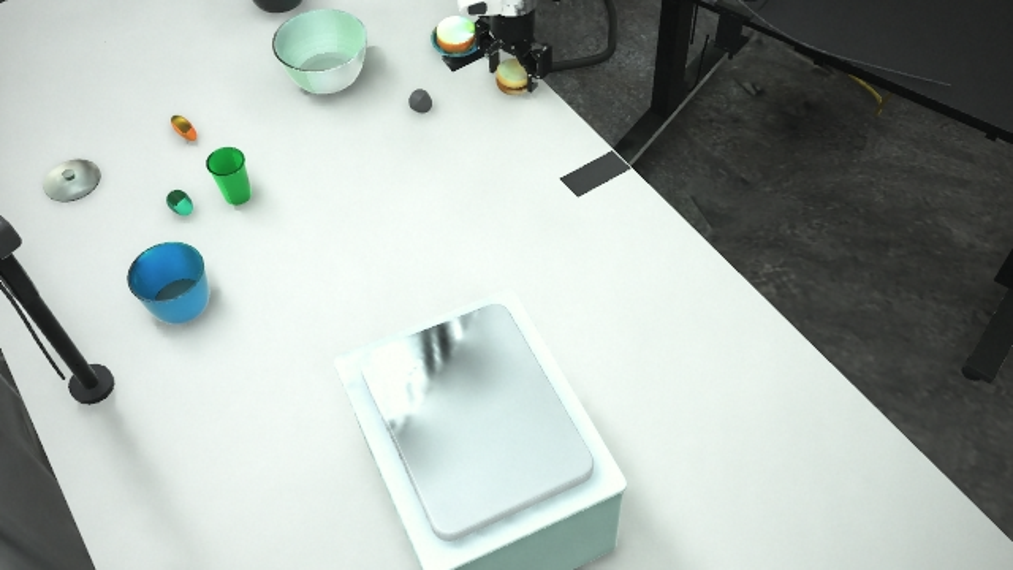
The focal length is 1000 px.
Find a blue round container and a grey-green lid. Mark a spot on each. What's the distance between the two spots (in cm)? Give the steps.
Blue round container: at (173, 290), depth ≈ 151.0 cm
Grey-green lid: at (87, 174), depth ≈ 164.5 cm
Gap in the image plane ≈ 26.4 cm
Depth gap = 164.5 - 151.0 = 13.5 cm
Distance = √(gap in the image plane² + depth gap²) = √(26.4² + 13.5²) = 29.7 cm
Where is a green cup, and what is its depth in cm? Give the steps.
Location: (235, 187)
Opposite edges: (217, 148), (247, 200)
Span in the image = √((247 - 217)² + (200 - 148)²) = 60 px
Actual span ≈ 9.4 cm
Distance = focal length × actual span / span in the image = 1000 × 9.4 / 60 = 156.7 cm
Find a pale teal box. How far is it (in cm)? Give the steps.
Location: (456, 426)
Opposite edges: (386, 492), (583, 407)
Span in the image = √((583 - 386)² + (492 - 407)²) = 215 px
Actual span ≈ 24.5 cm
Distance = focal length × actual span / span in the image = 1000 × 24.5 / 215 = 114.0 cm
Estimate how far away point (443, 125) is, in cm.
170.0
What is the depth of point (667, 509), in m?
1.293
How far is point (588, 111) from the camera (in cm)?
281.1
